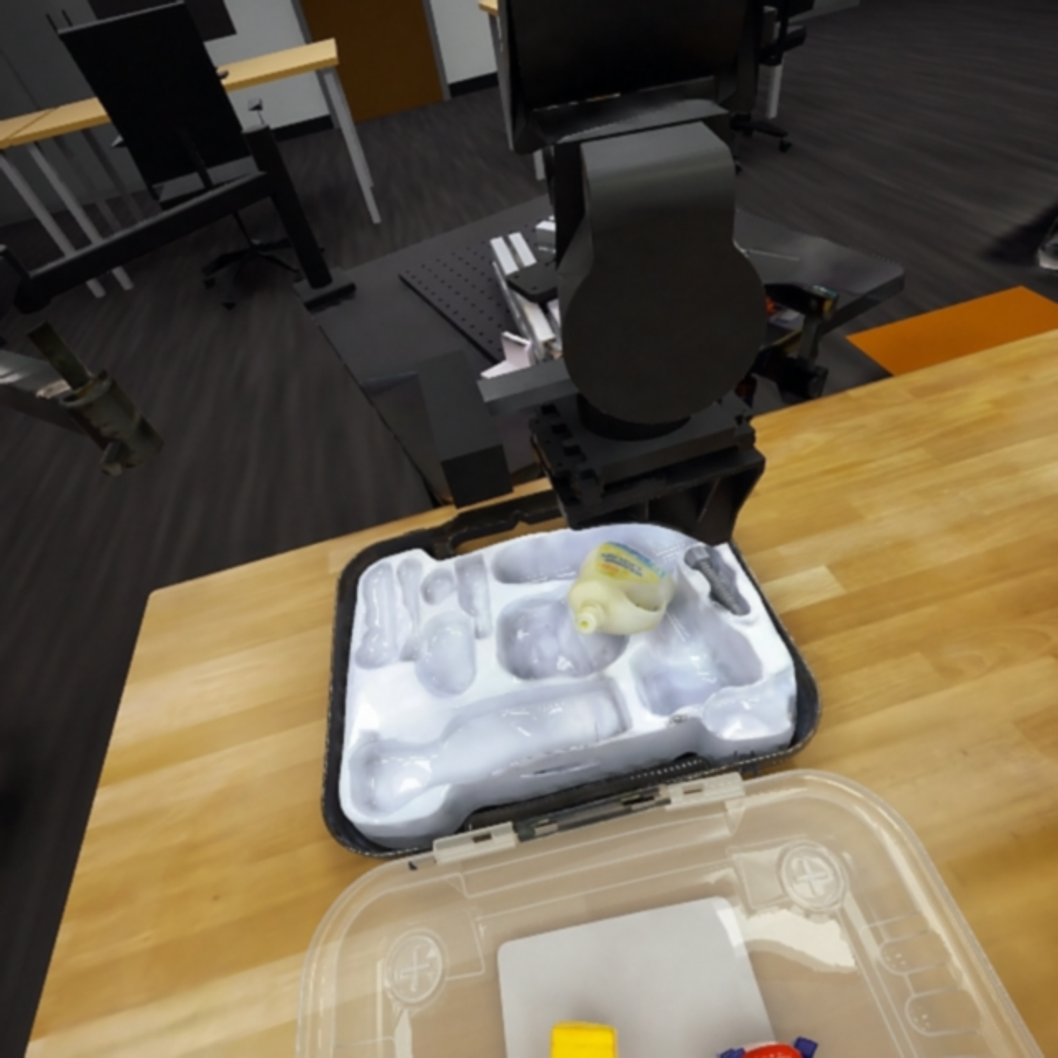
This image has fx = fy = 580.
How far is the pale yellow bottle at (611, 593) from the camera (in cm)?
34.9
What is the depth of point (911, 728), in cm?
34.1
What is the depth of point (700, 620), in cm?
37.0
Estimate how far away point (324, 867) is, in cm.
34.2
